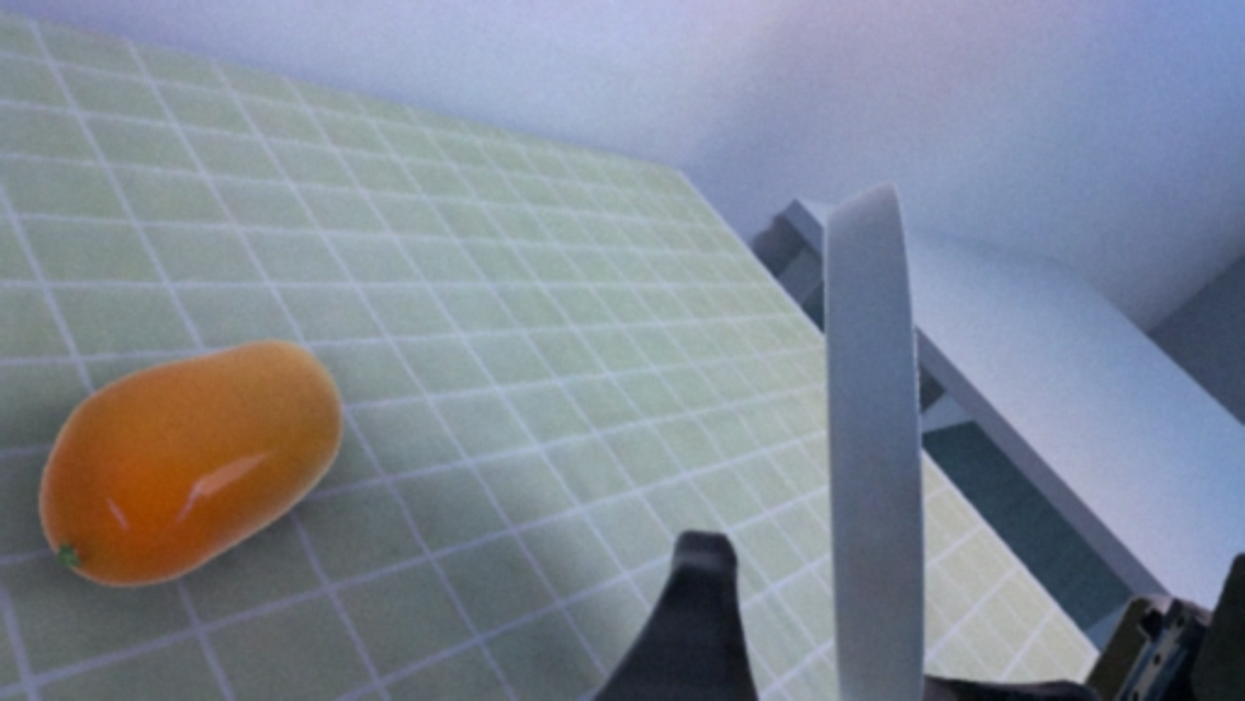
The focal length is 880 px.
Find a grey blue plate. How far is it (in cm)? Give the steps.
Pixel: (874, 293)
Opposite edges: (827, 442), (921, 440)
Span in the image = √((921 - 827)² + (442 - 440)²) = 94 px
Actual span ≈ 2.4 cm
Distance = focal length · actual span / span in the image = 880 · 2.4 / 94 = 22.5 cm
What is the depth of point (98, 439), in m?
0.252
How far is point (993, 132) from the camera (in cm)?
129.6
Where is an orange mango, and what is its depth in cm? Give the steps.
Pixel: (227, 458)
Opposite edges: (44, 531), (335, 385)
Span in the image = √((335 - 44)² + (531 - 385)²) = 326 px
Actual span ≈ 10.1 cm
Distance = focal length · actual span / span in the image = 880 · 10.1 / 326 = 27.3 cm
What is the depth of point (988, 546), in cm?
68.7
